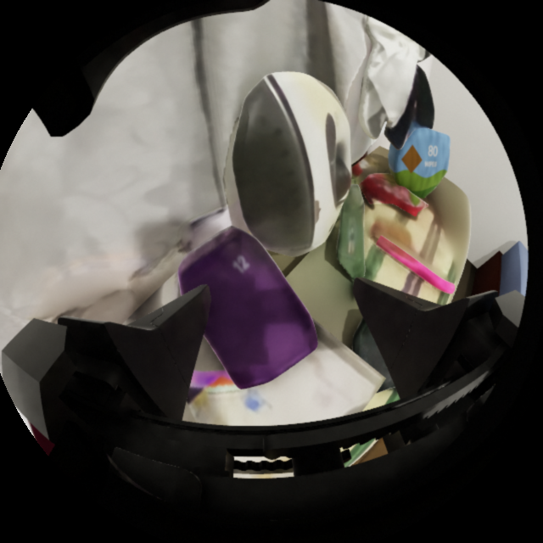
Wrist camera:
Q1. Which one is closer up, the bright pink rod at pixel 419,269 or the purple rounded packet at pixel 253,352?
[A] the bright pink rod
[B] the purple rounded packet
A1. B

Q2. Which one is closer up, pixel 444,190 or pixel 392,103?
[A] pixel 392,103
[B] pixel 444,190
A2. A

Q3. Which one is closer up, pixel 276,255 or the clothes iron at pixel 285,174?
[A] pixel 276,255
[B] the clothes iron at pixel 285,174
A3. B

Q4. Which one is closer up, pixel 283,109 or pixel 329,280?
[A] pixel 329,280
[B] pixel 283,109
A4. B

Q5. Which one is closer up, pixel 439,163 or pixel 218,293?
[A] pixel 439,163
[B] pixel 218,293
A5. B

